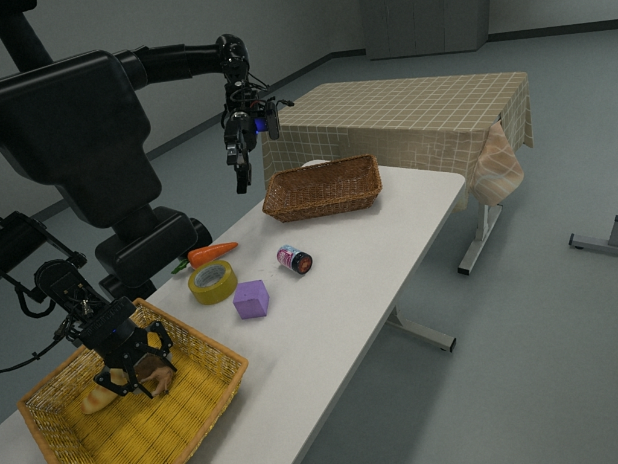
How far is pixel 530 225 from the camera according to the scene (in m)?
1.862

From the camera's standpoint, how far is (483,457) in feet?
3.645

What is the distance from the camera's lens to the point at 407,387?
1343 millimetres

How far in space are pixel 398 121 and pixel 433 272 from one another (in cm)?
76.9

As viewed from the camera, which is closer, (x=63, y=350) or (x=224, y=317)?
(x=224, y=317)

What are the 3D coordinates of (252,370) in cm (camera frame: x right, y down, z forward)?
(-10.8, 26.5, 68.1)

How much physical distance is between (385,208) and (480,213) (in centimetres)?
95.0

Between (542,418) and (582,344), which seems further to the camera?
(582,344)

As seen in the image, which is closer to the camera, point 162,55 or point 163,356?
point 163,356

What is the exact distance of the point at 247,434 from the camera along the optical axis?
58.5 cm

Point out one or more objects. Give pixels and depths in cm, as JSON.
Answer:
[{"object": "orange carrot", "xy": [197, 254], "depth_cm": 95.7}, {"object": "stand", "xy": [577, 242], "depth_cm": 163.5}, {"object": "brown wicker basket", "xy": [314, 205], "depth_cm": 97.8}, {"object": "purple block", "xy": [254, 302], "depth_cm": 75.6}, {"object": "yellow tape", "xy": [216, 290], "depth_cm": 83.4}, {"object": "yellow croissant", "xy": [99, 393], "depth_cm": 67.5}]

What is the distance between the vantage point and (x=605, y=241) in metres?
1.591

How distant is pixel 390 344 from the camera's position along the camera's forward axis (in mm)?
1508

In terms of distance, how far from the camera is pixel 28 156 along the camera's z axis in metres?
0.774

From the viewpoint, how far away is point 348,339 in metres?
0.683

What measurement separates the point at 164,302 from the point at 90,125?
0.463 metres

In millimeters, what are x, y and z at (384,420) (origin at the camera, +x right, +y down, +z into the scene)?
(271, 675, 1269)

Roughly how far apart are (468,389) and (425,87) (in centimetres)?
132.3
